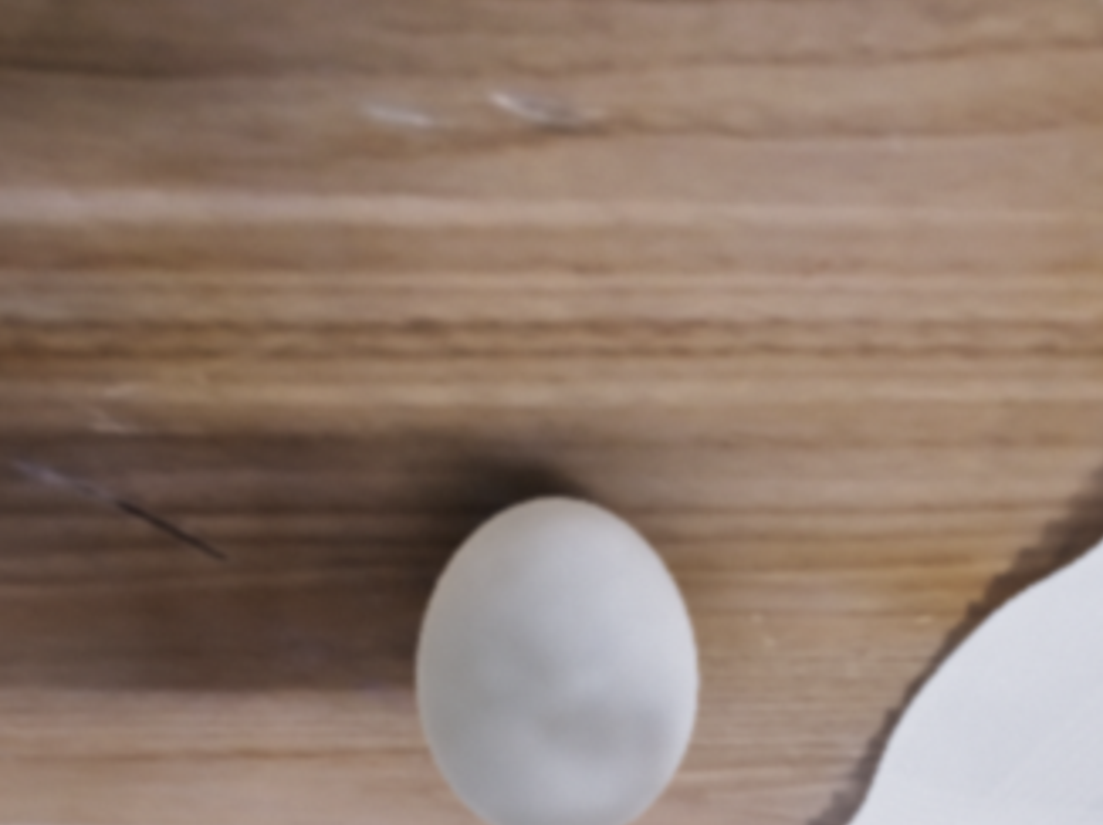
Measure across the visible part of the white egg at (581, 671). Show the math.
Physical span ≈ 4.1 cm
Endpoints: (417, 671), (696, 671)
Span in pixels = 696 - 417 = 279 px
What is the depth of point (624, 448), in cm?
13.1
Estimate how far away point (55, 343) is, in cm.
12.0
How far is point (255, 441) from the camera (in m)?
0.130
